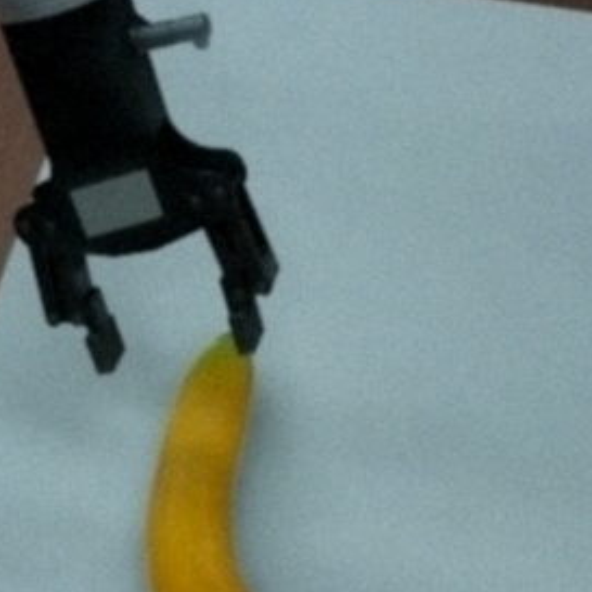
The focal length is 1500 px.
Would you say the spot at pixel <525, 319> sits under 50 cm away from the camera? No
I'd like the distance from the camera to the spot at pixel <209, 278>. Looks like 73.8 cm.
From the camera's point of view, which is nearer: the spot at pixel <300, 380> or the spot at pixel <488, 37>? The spot at pixel <300, 380> is nearer.
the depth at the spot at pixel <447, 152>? About 79.3 cm.
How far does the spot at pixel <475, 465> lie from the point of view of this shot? Looks like 68.0 cm.
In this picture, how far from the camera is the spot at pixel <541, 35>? The spot at pixel <541, 35> sits about 84.7 cm away.
